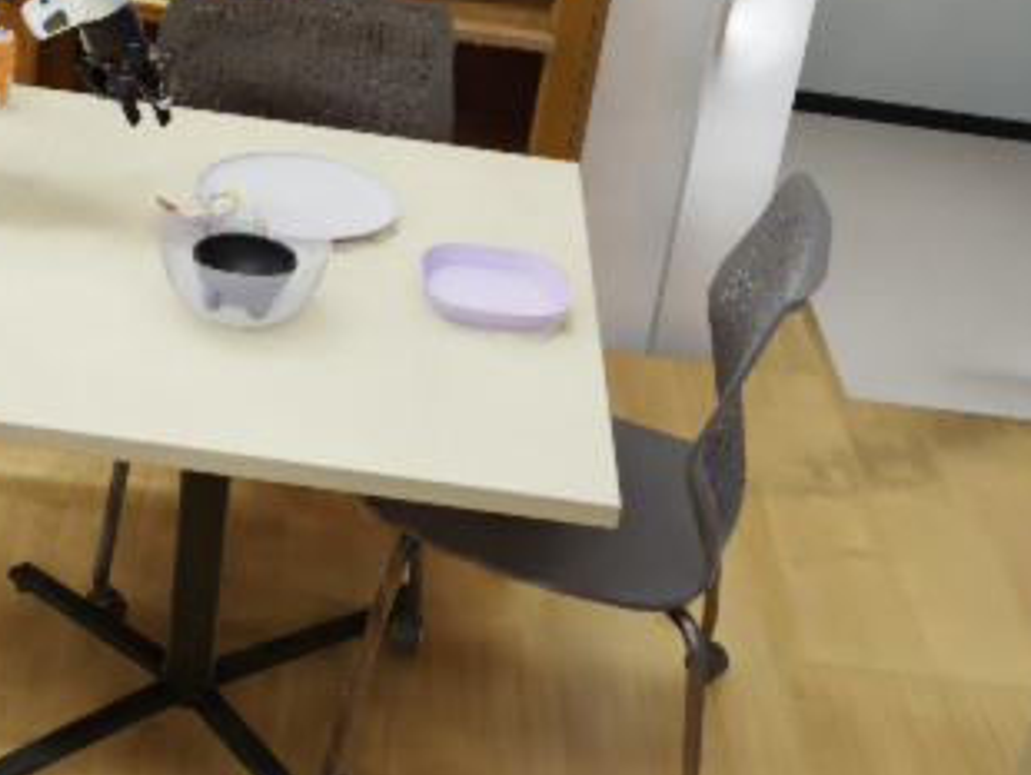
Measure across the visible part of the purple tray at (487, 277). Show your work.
Actual span ≈ 18.0 cm
Opposite edges: (423, 287), (571, 287)
Apparent span = 571 - 423 = 148 px
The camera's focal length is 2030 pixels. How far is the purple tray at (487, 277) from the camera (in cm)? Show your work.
Depth = focal length × actual span / apparent span = 2030 × 18.0 / 148 = 246.9 cm
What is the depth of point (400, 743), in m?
2.774
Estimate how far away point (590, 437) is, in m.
2.191
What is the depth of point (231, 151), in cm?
277.2
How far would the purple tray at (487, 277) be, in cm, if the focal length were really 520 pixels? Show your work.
Depth = focal length × actual span / apparent span = 520 × 18.0 / 148 = 63.2 cm
